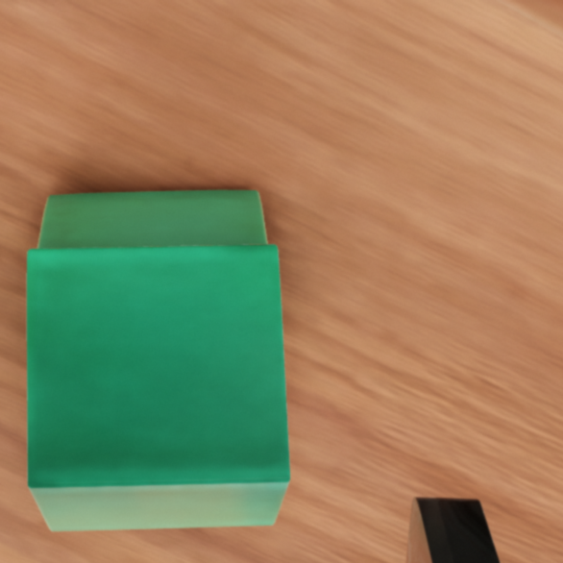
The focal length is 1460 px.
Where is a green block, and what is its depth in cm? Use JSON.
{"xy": [182, 354], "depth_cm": 16.6}
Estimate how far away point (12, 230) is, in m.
0.203
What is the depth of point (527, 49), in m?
0.191
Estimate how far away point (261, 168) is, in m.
0.199
